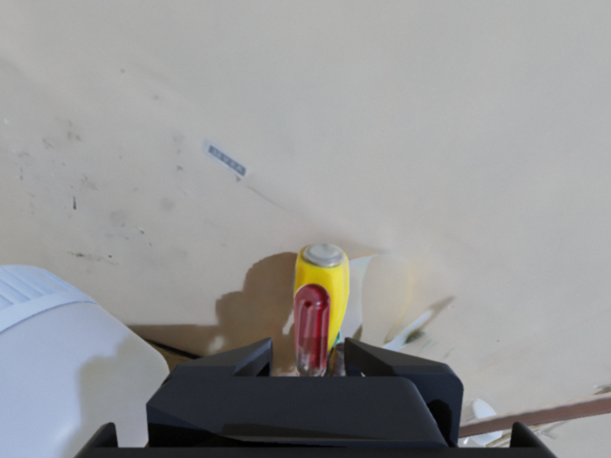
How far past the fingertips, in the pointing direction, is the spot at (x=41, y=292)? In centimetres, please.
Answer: Still 3.7 cm.
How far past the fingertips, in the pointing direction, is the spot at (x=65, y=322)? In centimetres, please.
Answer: Still 2.6 cm.
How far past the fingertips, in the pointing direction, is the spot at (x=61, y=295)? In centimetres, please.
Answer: Still 4.5 cm.
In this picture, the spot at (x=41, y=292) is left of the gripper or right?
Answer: Left, as far as I can tell.
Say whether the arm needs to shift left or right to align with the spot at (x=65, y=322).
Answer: From what I can see, left.
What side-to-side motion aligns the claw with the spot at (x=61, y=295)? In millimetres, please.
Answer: Close to 166 mm to the left.
